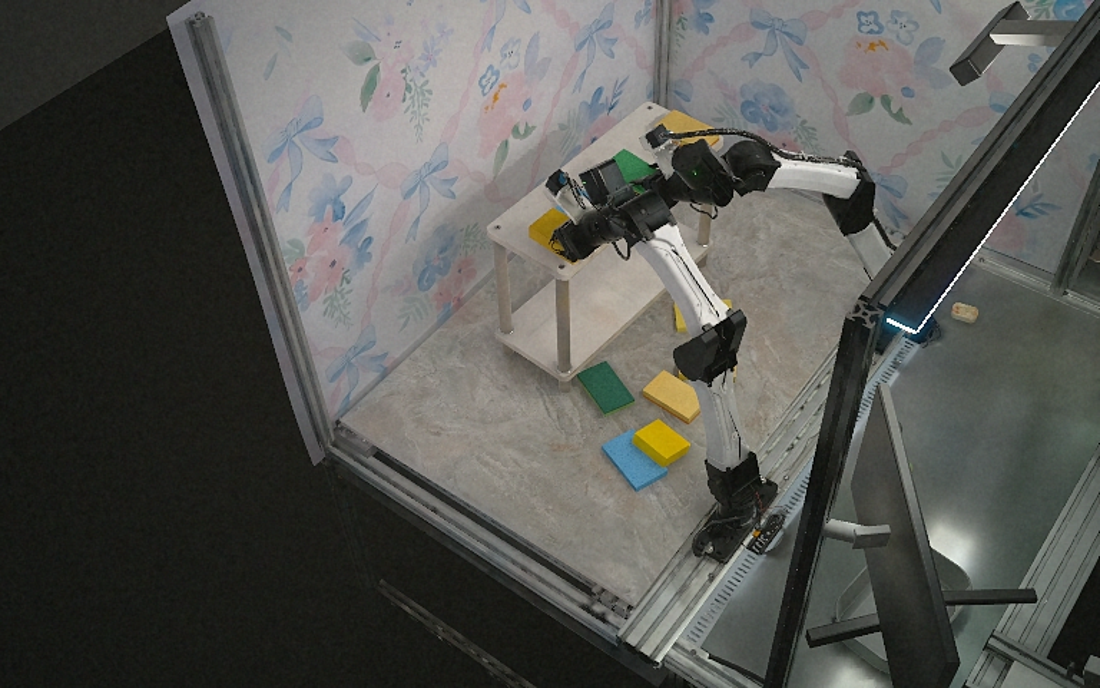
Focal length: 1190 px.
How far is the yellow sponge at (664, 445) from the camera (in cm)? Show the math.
True size: about 8.8 cm
Edge pixels: (642, 428), (678, 457)
Size in the image = sqrt((678 - 642)^2 + (457 - 428)^2) = 46 px
Distance = focal length * true size / size in the image = 1190 * 8.8 / 46 = 227.7 cm
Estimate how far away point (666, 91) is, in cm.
292.2
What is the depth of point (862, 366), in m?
1.243
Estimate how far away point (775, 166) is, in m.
2.059
